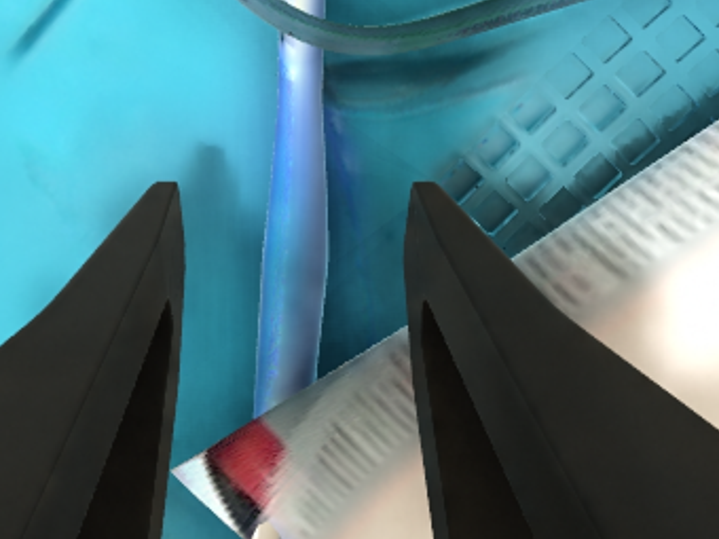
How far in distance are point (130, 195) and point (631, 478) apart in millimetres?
96

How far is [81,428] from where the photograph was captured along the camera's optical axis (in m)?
0.063

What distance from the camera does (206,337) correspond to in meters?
0.144

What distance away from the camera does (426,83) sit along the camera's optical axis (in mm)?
131

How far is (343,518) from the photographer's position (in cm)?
14.2

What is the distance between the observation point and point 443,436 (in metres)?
0.099

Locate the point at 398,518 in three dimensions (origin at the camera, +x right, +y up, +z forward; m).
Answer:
(0.005, -0.038, 0.141)

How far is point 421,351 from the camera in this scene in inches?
4.05

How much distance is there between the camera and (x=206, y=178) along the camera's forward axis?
5.27 inches

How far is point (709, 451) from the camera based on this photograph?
61 millimetres

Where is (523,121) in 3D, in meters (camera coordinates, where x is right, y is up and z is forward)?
(0.026, 0.024, 0.137)

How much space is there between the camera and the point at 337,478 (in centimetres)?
13.8

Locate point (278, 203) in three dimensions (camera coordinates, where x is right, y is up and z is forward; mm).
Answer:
(-12, 10, 126)

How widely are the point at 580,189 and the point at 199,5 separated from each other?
2.67 inches
